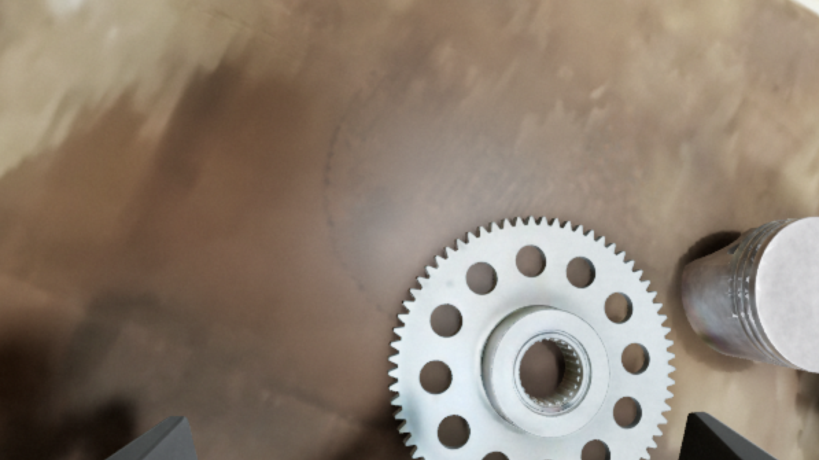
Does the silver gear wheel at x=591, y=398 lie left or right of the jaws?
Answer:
right
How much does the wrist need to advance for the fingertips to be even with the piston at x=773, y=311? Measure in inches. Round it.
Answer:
3 inches
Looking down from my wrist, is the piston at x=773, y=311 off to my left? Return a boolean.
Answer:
false
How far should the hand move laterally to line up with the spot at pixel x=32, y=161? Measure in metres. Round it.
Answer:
left by 0.13 metres
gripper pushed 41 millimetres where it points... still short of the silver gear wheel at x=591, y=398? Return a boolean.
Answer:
true
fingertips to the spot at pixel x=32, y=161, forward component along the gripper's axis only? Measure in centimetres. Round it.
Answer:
10 centimetres
